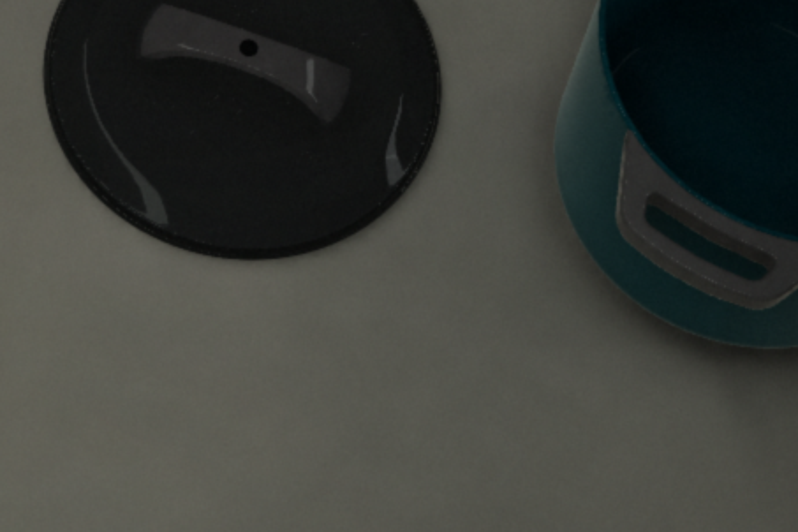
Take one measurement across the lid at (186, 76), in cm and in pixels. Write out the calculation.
Physical size: about 11.2 cm
Edges: (44, 62), (440, 101)
Size in pixels = sqrt((440 - 44)^2 + (101 - 62)^2) = 398 px
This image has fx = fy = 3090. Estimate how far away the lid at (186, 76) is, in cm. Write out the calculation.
Depth = focal length * physical size / size in pixels = 3090 * 11.2 / 398 = 87.0 cm
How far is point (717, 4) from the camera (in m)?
0.884
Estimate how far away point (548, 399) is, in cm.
83.6
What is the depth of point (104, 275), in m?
0.848
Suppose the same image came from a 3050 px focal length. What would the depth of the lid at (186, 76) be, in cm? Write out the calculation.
Depth = focal length * physical size / size in pixels = 3050 * 11.2 / 398 = 85.8 cm
